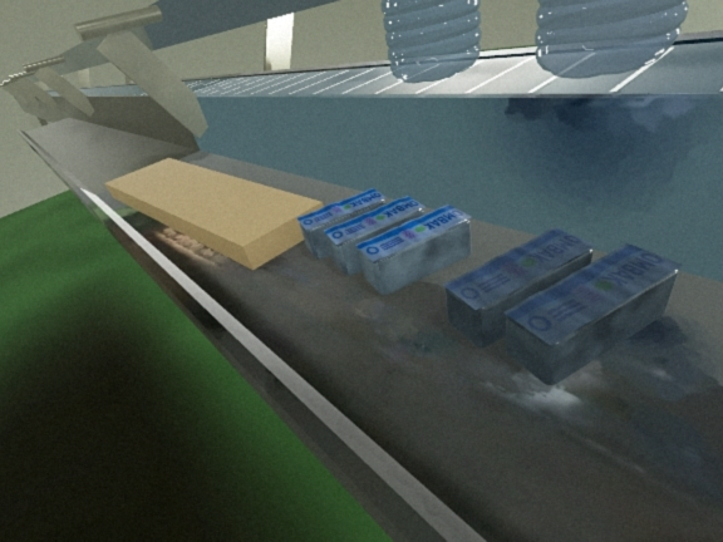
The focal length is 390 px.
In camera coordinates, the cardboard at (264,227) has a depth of 272 mm.
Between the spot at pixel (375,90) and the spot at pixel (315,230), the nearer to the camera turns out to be the spot at pixel (315,230).
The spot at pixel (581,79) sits 207 mm from the camera.
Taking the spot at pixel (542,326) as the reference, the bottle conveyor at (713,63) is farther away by 38 mm.
